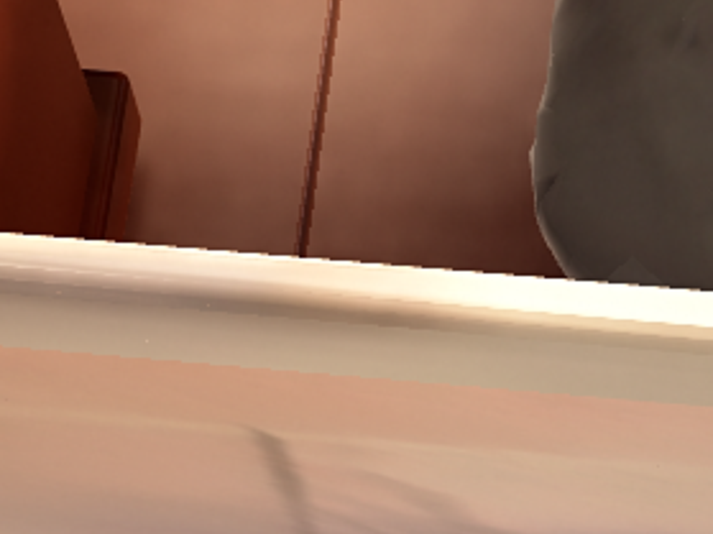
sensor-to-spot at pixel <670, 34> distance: 103 cm
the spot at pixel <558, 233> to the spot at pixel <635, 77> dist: 6 cm
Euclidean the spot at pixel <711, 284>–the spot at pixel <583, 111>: 7 cm
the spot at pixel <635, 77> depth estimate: 102 cm
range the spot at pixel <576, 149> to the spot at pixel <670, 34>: 5 cm
